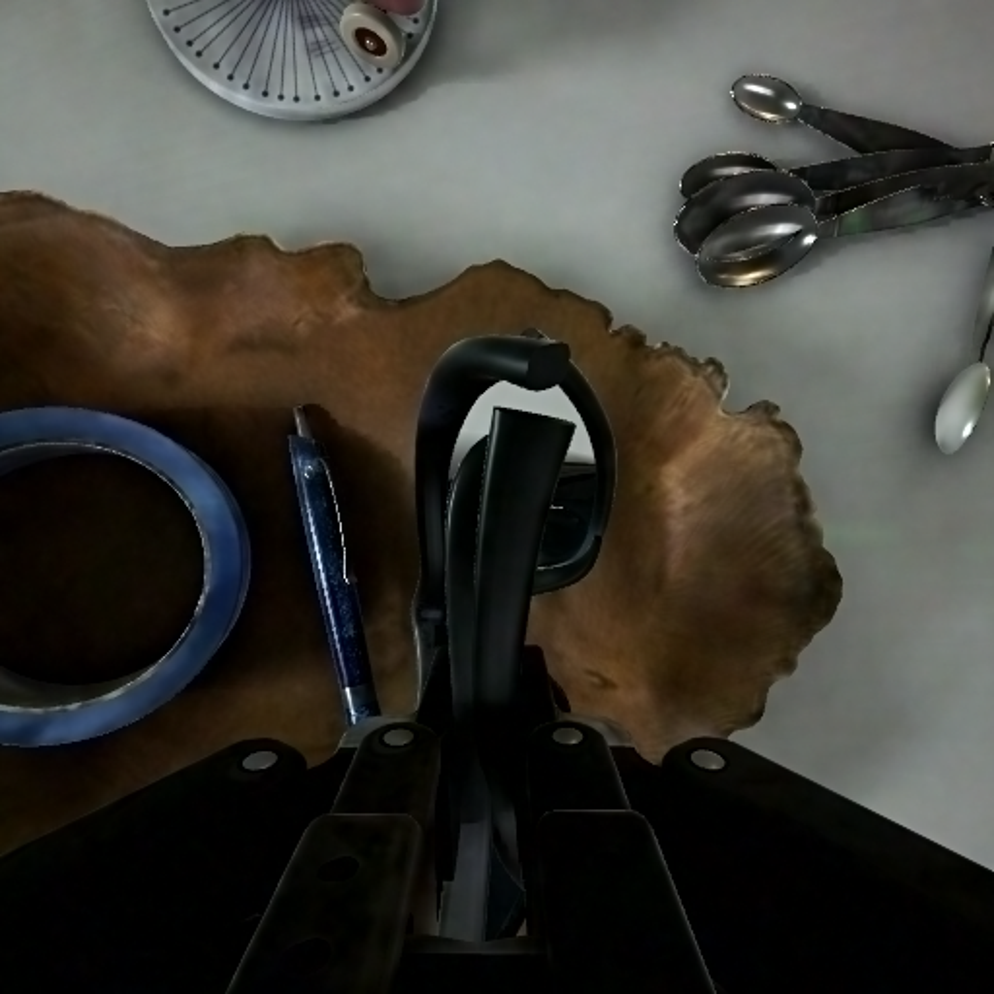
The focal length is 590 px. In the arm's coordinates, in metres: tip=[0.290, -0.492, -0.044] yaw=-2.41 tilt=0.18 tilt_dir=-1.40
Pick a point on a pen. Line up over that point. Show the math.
Pen: at (336, 558)
Going straight down, the gripper lands at: (484, 670)
Offset right in the picture ≈ -0.044 m
Offset up in the picture ≈ 0.025 m
Picture right, in the arm's axes = (cos(yaw), sin(yaw)) = (cos(-2.41), sin(-2.41)) = (-0.744, -0.668)
Picture up, in the arm's axes = (-sin(yaw), cos(yaw)) = (0.668, -0.744)
Move = offset right × picture right + offset up × picture up = -0.044 × (-0.744, -0.668) + 0.025 × (0.668, -0.744) = (0.049, 0.011) m
Goal = tip + move = (0.290, -0.492) + (0.049, 0.011) = (0.339, -0.481) m
Length of the move = √(0.049² + 0.011²) = 0.050 m
Lined up already (within 0.02 m)? 0.050 ≥ 0.02, so no
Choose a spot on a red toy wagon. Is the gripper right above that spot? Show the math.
Red toy wagon: at (364, 18)
Going straight down, the gripper lands at: (484, 670)
Offset right in the picture ≈ -0.036 m
Offset up in the picture ≈ 0.198 m
Picture right, in the arm's axes = (cos(yaw), sin(yaw)) = (cos(-2.41), sin(-2.41)) = (-0.744, -0.668)
Picture up, in the arm's axes = (-sin(yaw), cos(yaw)) = (0.668, -0.744)
Move = offset right × picture right + offset up × picture up = -0.036 × (-0.744, -0.668) + 0.198 × (0.668, -0.744) = (0.159, -0.123) m
Goal = tip + move = (0.290, -0.492) + (0.159, -0.123) = (0.449, -0.615) m
Length of the move = √(0.159² + (-0.123)²) = 0.201 m
Lined up (within 0.02 m)? 0.201 ≥ 0.02, so no
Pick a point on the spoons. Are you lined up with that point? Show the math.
Spoons: at (771, 230)
Going straight down, the gripper lands at: (484, 670)
Offset right in the picture ≈ 0.115 m
Offset up in the picture ≈ 0.147 m
Picture right, in the arm's axes = (cos(yaw), sin(yaw)) = (cos(-2.41), sin(-2.41)) = (-0.744, -0.668)
Picture up, in the arm's axes = (-sin(yaw), cos(yaw)) = (0.668, -0.744)
Move = offset right × picture right + offset up × picture up = 0.115 × (-0.744, -0.668) + 0.147 × (0.668, -0.744) = (0.013, -0.186) m
Goal = tip + move = (0.290, -0.492) + (0.013, -0.186) = (0.303, -0.678) m
Length of the move = √(0.013² + (-0.186)²) = 0.186 m
Lined up (within 0.02 m)? 0.186 ≥ 0.02, so no
